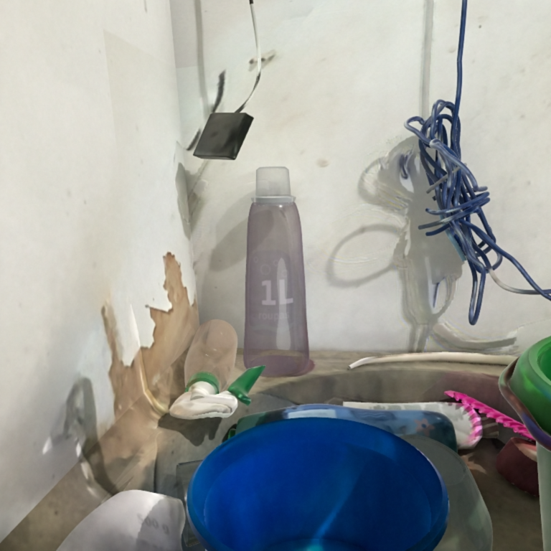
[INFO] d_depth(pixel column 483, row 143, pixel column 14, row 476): 25.3 centimetres
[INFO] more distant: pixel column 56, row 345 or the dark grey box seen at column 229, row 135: the dark grey box seen at column 229, row 135
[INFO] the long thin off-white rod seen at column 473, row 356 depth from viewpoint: 61.8 centimetres
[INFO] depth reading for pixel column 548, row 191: 58.2 centimetres
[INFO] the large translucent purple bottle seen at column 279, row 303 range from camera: 60.2 centimetres
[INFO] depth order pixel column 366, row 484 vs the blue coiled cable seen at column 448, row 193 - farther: the blue coiled cable seen at column 448, row 193
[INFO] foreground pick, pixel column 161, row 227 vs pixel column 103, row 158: pixel column 103, row 158
